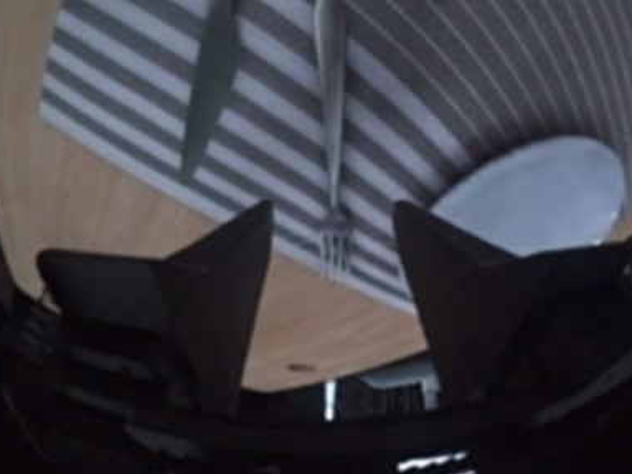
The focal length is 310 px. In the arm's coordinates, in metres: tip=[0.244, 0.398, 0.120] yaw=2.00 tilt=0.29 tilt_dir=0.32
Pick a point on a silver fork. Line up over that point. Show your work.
Silver fork: at (330, 48)
Spot straight below the gripper: (332, 136)
Gap right in the picture ≈ -0.002 m
Gap up in the picture ≈ 0.045 m
Picture right, in the arm's axes = (cos(yaw), sin(yaw)) = (cos(2.00), sin(2.00)) = (-0.416, 0.909)
Picture up, in the arm's axes = (-sin(yaw), cos(yaw)) = (-0.909, -0.416)
Move = gap right × picture right + gap up × picture up = -0.002 × (-0.416, 0.909) + 0.045 × (-0.909, -0.416) = (-0.040, -0.021) m
Target = tip + move = (0.244, 0.398) + (-0.040, -0.021) = (0.204, 0.377) m
Length of the move = √((-0.040)² + (-0.021)²) = 0.045 m
Lined up already (within 0.02 m)? 0.045 ≥ 0.02, so no
